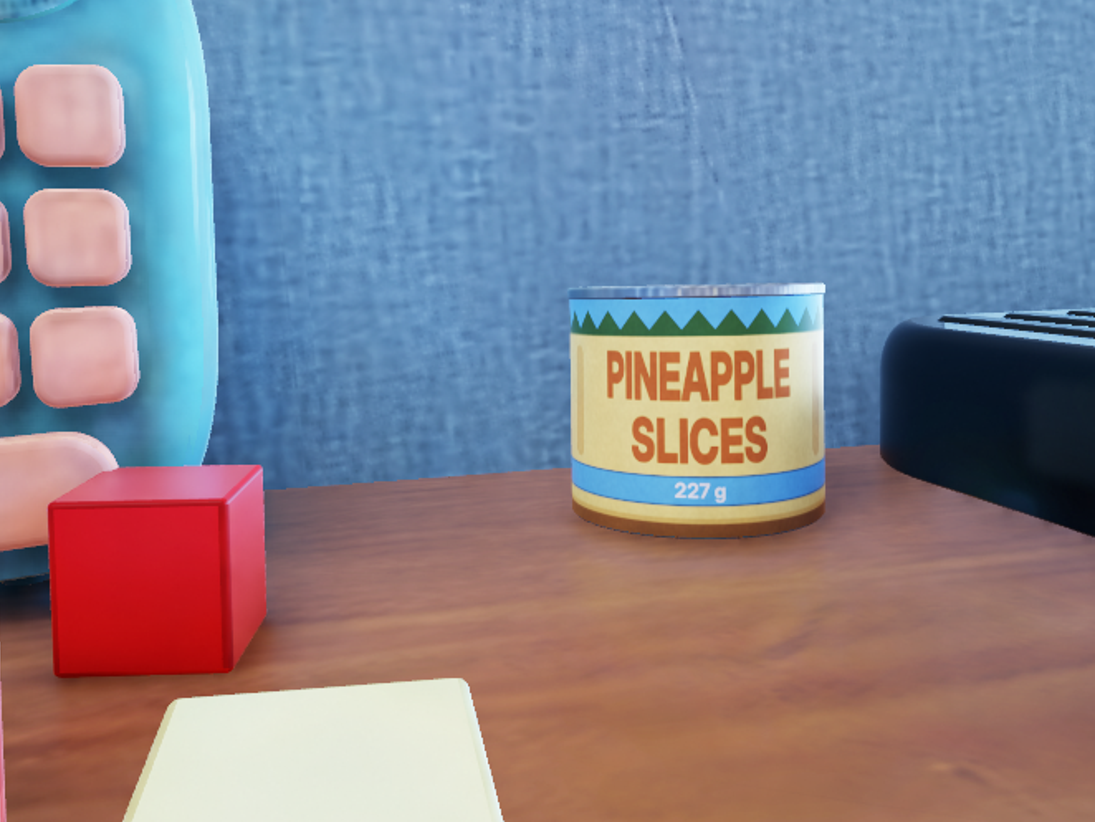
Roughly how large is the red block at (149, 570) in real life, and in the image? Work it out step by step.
Real size ≈ 3.8 cm
Edges: (49, 573), (264, 568)
Size in the image = √((264 − 49)² + (573 − 568)²) = 215 px
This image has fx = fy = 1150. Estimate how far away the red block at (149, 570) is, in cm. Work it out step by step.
Depth = focal length × real size ÷ size in the image = 1150 × 3.8 ÷ 215 = 20.3 cm
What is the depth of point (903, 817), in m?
0.140
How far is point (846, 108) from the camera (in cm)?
37.7
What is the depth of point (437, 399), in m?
0.345
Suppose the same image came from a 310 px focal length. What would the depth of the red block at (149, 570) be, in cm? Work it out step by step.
Depth = focal length × real size ÷ size in the image = 310 × 3.8 ÷ 215 = 5.5 cm
